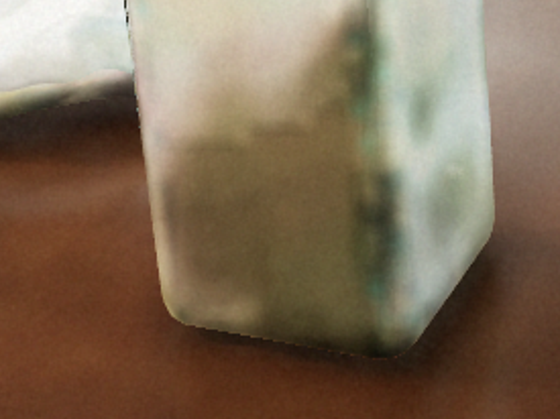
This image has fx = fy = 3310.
Work out how far pixel x=379, y=102 is from the camera's viewpoint. Measure in millimeters. Just the number.

468

Work out how far the small clear jar seen at x=357, y=55 is from the camera's viewpoint. Measure in millimeters. Just the number.

463

Work out how far pixel x=237, y=273 is from the camera's viewpoint. Measure in millimeters. Just the number.

493

Work out how far pixel x=231, y=273 is from the camera's viewpoint. Measure in millimeters. Just the number.

493

Work out how far pixel x=330, y=161 is from the camera's viewpoint. Measure in millimeters. Just the number.

474

Work out how far pixel x=280, y=27 is from the camera's viewpoint. Measure in millimeters. Just the number.

466

